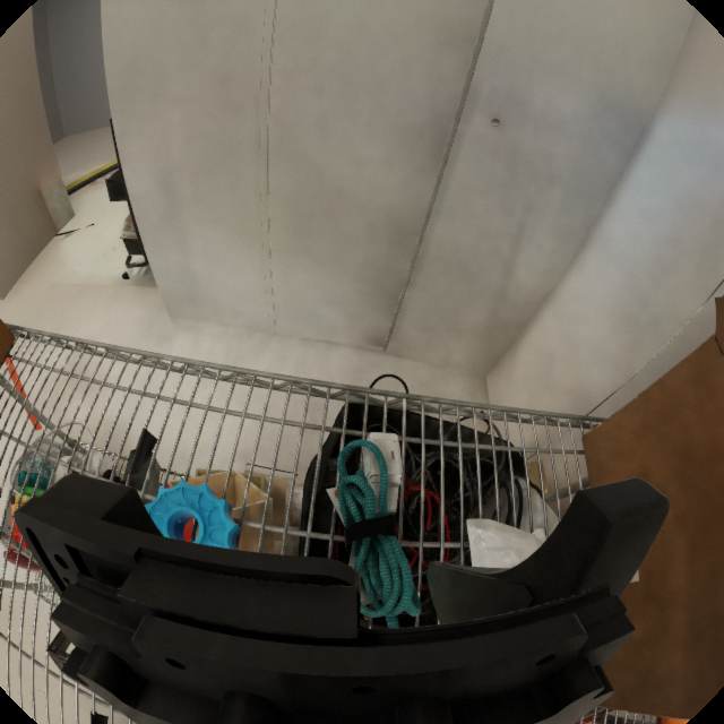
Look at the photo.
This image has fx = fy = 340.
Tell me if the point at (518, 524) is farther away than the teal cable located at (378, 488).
yes
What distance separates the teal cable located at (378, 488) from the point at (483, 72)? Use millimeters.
around 776 millimeters
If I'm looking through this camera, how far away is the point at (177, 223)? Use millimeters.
around 833 millimeters
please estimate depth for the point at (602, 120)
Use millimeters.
around 470 millimeters
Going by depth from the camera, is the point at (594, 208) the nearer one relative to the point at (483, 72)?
no
